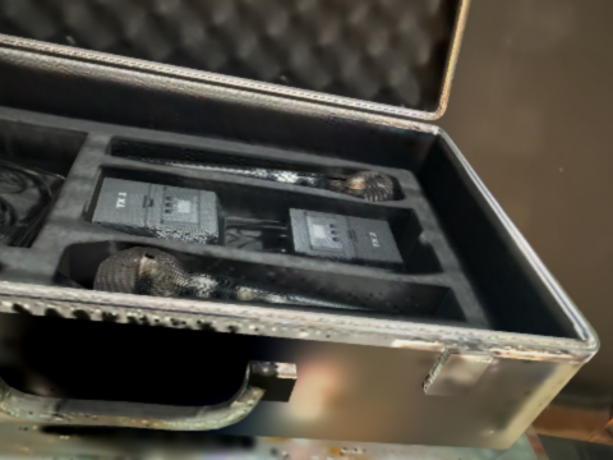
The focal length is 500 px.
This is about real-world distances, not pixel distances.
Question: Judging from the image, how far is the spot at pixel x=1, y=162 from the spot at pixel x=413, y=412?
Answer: Around 381 millimeters, point to point.

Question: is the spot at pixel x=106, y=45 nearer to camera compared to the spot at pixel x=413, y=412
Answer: No

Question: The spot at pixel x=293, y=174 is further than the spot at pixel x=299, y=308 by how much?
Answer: 140 millimeters behind.

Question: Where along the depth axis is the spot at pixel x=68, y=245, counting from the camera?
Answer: I'd estimate 307 millimeters.

